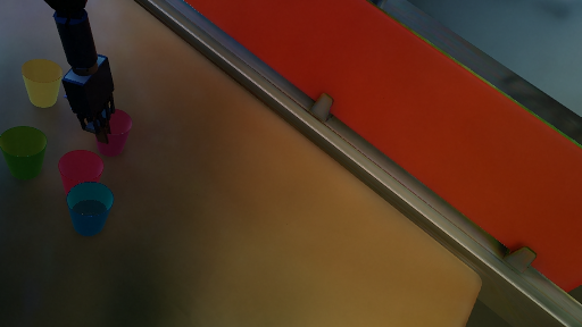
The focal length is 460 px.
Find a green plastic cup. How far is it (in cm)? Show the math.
Position in the image: (19, 152)
Endpoints: (23, 126), (23, 179)
Span in the image = 179 - 126 = 53 px
True span: about 10.1 cm
Distance from the camera = focal length * true span / span in the image = 460 * 10.1 / 53 = 87.7 cm
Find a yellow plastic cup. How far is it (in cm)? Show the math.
Position in the image: (44, 94)
Endpoints: (42, 59), (42, 107)
Span in the image = 107 - 59 = 48 px
True span: about 10.6 cm
Distance from the camera = focal length * true span / span in the image = 460 * 10.6 / 48 = 101.6 cm
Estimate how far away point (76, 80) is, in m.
0.77
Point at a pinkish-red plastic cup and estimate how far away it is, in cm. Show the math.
Position in the image: (76, 164)
Endpoints: (60, 176), (102, 159)
Span in the image = sqrt((102 - 60)^2 + (176 - 159)^2) = 45 px
True span: about 8.1 cm
Distance from the camera = focal length * true span / span in the image = 460 * 8.1 / 45 = 82.8 cm
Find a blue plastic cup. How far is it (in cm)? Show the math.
Position in the image: (92, 207)
Endpoints: (89, 181), (89, 235)
Span in the image = 235 - 181 = 54 px
True span: about 10.0 cm
Distance from the camera = focal length * true span / span in the image = 460 * 10.0 / 54 = 85.2 cm
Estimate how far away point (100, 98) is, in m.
0.83
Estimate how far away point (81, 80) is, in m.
0.77
